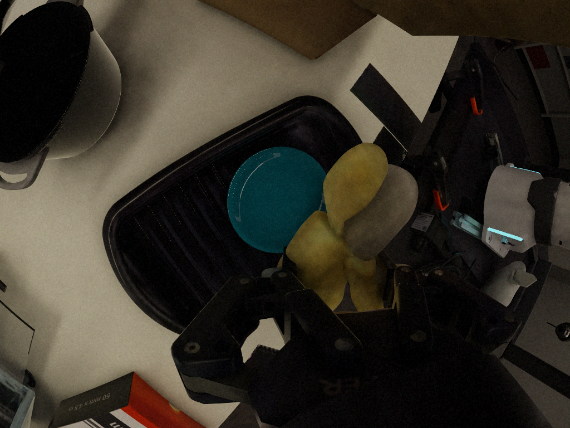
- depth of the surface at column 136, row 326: 22.6cm.
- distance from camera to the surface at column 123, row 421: 18.1cm.
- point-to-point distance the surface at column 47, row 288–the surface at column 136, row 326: 11.0cm.
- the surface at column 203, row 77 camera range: 20.5cm.
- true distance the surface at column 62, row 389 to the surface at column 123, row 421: 12.4cm.
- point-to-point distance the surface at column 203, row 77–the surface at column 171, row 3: 9.2cm.
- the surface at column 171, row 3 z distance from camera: 17.6cm.
